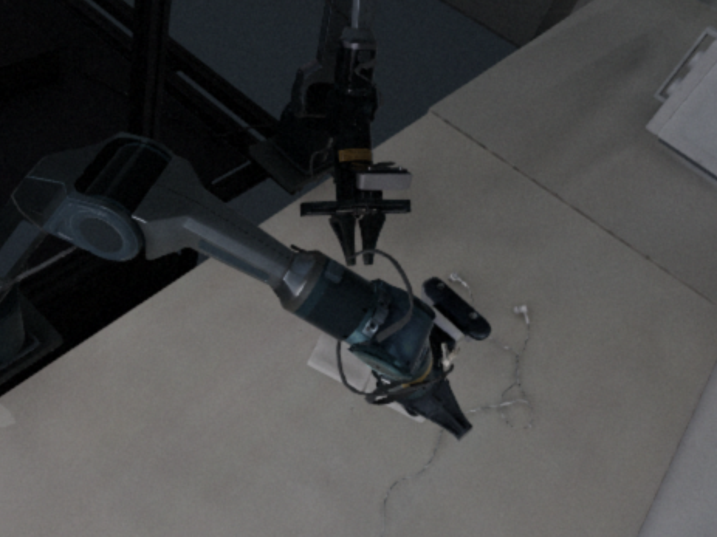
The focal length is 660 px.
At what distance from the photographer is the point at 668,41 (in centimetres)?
199.3

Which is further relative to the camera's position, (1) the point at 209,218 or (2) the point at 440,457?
(2) the point at 440,457

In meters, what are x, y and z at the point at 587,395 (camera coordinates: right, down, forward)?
(0.345, 0.192, 1.064)

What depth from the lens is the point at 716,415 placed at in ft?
3.33

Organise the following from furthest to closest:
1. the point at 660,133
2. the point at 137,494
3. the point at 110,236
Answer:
the point at 660,133, the point at 137,494, the point at 110,236

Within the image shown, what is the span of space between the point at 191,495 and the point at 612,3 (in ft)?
6.35

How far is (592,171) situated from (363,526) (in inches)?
37.43

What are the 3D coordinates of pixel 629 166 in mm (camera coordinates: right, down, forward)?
(584, -226, 1502)

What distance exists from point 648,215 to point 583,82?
0.46m

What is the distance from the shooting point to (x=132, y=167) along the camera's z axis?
0.51 m

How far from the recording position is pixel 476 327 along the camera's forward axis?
2.200ft

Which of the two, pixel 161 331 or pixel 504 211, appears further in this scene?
pixel 504 211

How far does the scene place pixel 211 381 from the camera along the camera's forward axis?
876mm

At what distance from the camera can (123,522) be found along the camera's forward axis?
0.73 metres

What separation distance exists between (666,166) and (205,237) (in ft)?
4.36

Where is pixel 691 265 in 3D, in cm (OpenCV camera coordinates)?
(62.9, -0.9, 133.9)

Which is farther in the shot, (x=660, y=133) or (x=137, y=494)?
(x=660, y=133)

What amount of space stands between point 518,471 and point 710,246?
2.407 ft

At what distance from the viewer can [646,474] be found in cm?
100.6

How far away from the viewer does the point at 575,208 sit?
1.35 meters

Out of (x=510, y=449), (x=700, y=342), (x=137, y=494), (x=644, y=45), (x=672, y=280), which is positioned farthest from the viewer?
(x=644, y=45)

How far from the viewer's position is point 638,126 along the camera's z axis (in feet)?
5.34

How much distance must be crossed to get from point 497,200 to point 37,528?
3.150 feet
